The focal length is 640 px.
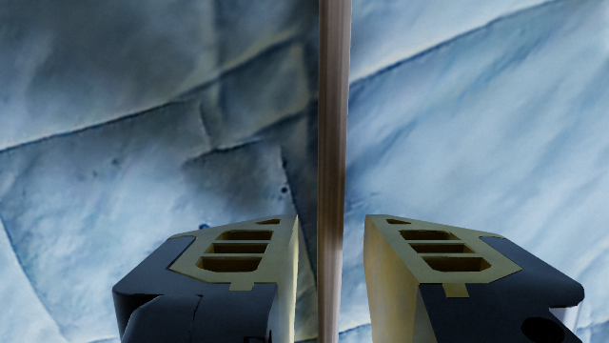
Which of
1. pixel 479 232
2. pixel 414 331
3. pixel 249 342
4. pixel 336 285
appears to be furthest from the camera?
pixel 336 285

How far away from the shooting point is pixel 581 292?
0.321 ft

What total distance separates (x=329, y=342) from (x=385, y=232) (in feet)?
0.183

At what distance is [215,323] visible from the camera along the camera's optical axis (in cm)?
8.4

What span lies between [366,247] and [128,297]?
0.077 metres

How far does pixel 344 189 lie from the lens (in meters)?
0.157

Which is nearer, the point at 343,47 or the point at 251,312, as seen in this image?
the point at 251,312

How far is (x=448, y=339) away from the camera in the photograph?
0.291 ft

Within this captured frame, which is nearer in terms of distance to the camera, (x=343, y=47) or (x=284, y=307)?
(x=284, y=307)

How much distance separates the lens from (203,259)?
0.381 feet

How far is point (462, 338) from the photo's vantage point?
89 mm

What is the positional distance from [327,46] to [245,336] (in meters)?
0.075

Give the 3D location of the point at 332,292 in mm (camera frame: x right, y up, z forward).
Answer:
(7, -32, 170)

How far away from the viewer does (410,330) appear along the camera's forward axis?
0.108m

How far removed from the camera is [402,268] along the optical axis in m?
0.113

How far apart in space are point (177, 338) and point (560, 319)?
0.057 m

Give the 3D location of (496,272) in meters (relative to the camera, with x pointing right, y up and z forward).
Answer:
(0.032, -0.017, 0.106)
